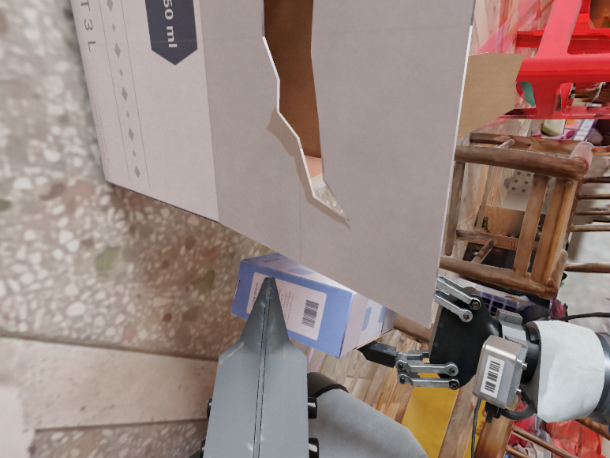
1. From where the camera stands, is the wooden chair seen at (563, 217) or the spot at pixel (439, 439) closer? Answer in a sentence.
Depth-wise, of the wooden chair seen at (563, 217) and the spot at pixel (439, 439), the nearer is the wooden chair seen at (563, 217).
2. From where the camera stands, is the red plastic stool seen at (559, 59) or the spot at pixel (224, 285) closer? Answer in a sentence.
Depth-wise, of the red plastic stool seen at (559, 59) and the spot at pixel (224, 285), the nearer is the spot at pixel (224, 285).
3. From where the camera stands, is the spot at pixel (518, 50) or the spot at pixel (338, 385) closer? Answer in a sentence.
Depth-wise, of the spot at pixel (518, 50) and the spot at pixel (338, 385), the nearer is the spot at pixel (338, 385).
